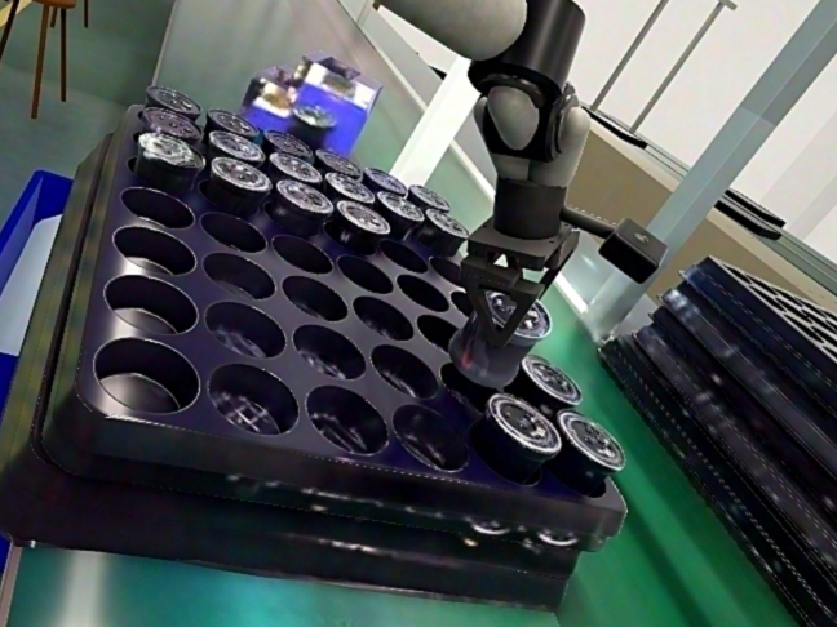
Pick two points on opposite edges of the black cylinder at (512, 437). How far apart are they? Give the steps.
Actual size ≈ 6.5 cm
Edges: (485, 410), (541, 465)
Size in the image = sqrt((541 - 485)^2 + (465 - 410)^2) = 78 px
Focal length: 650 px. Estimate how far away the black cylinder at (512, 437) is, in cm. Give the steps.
Distance from the camera = focal length * actual size / size in the image = 650 * 6.5 / 78 = 54.2 cm
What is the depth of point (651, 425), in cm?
103.5
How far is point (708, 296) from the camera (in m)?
1.004
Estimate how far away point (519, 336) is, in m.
0.565
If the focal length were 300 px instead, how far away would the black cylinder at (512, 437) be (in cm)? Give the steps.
Distance from the camera = focal length * actual size / size in the image = 300 * 6.5 / 78 = 25.0 cm
